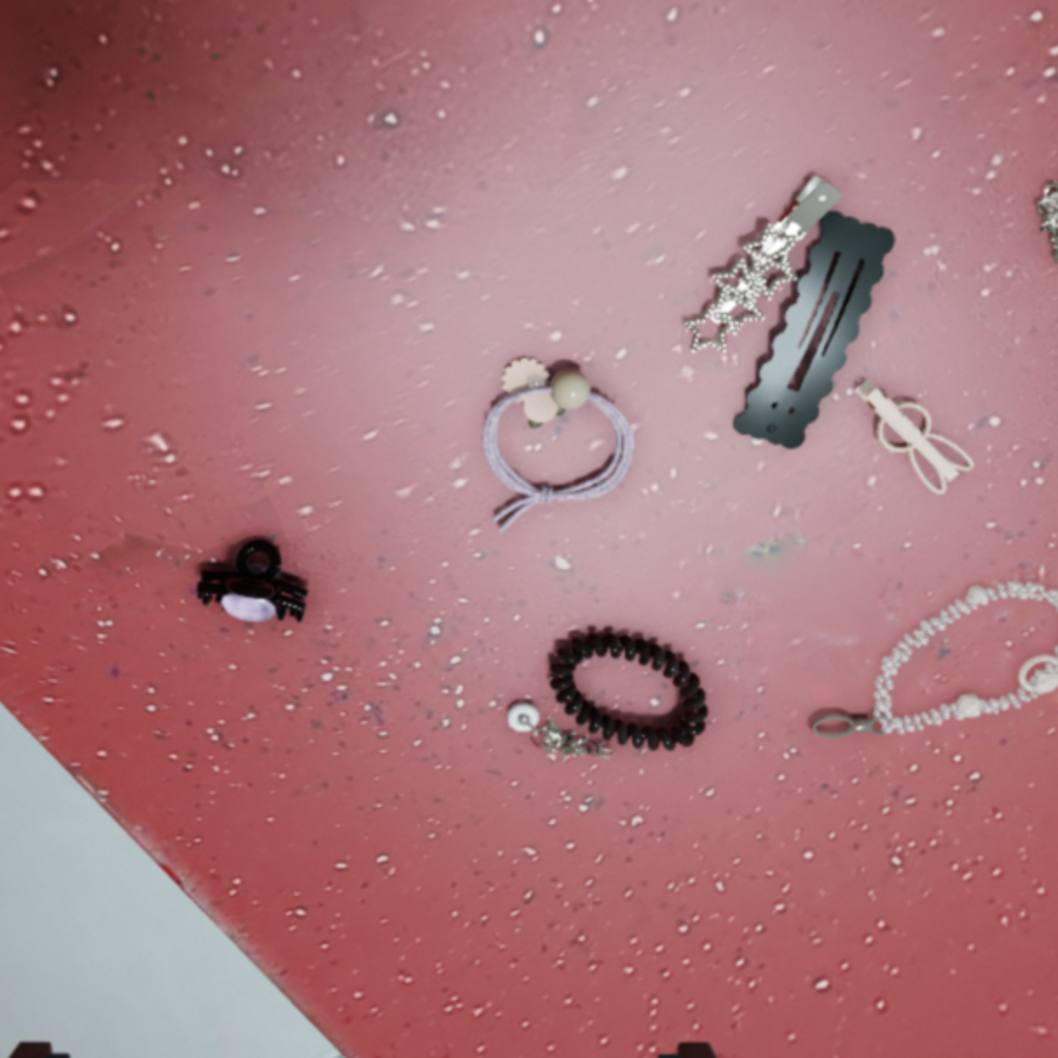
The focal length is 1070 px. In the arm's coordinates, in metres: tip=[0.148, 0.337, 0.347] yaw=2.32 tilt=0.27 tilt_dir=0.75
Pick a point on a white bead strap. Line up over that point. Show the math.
White bead strap: pixel (1044, 683)
Where the gripper would land: (412, 440)
Error right in the picture ~ 0.249 m
Error up in the picture ~ -0.099 m
Picture right, in the arm's axes = (cos(yaw), sin(yaw)) = (cos(2.32), sin(2.32)) = (-0.681, 0.732)
Picture up, in the arm's axes = (-sin(yaw), cos(yaw)) = (-0.732, -0.681)
Move = error right * picture right + error up * picture up = 0.249 * (-0.681, 0.732) + (-0.099) * (-0.732, -0.681) = (-0.097, 0.250) m
New position = tip + move = (0.148, 0.337) + (-0.097, 0.250) = (0.051, 0.587) m
Length of the move = sqrt((-0.097)**2 + 0.250**2) = 0.268 m
Lined up already (within 0.02 m)? 0.268 >= 0.02, so no
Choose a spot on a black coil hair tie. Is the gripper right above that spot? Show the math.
Black coil hair tie: pixel (563, 695)
Where the gripper would land: (412, 440)
Error right in the picture ~ 0.058 m
Error up in the picture ~ -0.103 m
Picture right, in the arm's axes = (cos(yaw), sin(yaw)) = (cos(2.32), sin(2.32)) = (-0.681, 0.732)
Picture up, in the arm's axes = (-sin(yaw), cos(yaw)) = (-0.732, -0.681)
Move = error right * picture right + error up * picture up = 0.058 * (-0.681, 0.732) + (-0.103) * (-0.732, -0.681) = (0.036, 0.113) m
New position = tip + move = (0.148, 0.337) + (0.036, 0.113) = (0.184, 0.450) m
Length of the move = sqrt(0.036**2 + 0.113**2) = 0.119 m
Lined up (within 0.02 m)? 0.119 >= 0.02, so no
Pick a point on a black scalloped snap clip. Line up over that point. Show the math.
Black scalloped snap clip: pixel (805, 402)
Where the gripper would land: (412, 440)
Error right in the picture ~ 0.142 m
Error up in the picture ~ 0.017 m
Picture right, in the arm's axes = (cos(yaw), sin(yaw)) = (cos(2.32), sin(2.32)) = (-0.681, 0.732)
Picture up, in the arm's axes = (-sin(yaw), cos(yaw)) = (-0.732, -0.681)
Move = error right * picture right + error up * picture up = 0.142 * (-0.681, 0.732) + 0.017 * (-0.732, -0.681) = (-0.109, 0.092) m
New position = tip + move = (0.148, 0.337) + (-0.109, 0.092) = (0.039, 0.429) m
Length of the move = sqrt((-0.109)**2 + 0.092**2) = 0.143 m
Lined up already (within 0.02 m)? 0.143 >= 0.02, so no
